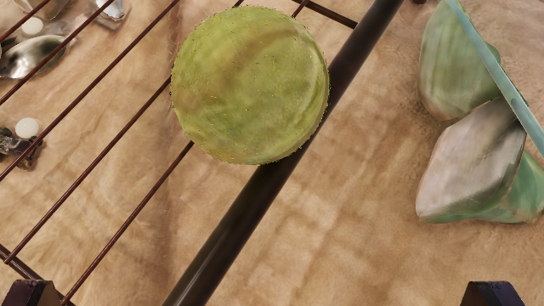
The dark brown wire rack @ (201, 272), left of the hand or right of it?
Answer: left
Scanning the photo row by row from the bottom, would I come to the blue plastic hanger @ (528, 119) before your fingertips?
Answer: nope
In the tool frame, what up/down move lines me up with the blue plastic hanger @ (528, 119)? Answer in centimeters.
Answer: down: 2.9
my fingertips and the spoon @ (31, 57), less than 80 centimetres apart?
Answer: yep
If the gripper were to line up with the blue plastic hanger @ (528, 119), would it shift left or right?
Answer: right
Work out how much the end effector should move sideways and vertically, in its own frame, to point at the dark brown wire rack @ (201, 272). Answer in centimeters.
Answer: left: 1.9, down: 5.4
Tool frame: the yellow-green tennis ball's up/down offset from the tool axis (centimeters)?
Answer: up: 1.7
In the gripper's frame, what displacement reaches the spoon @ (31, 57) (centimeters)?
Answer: left: 18.8, down: 6.7, forward: 28.9
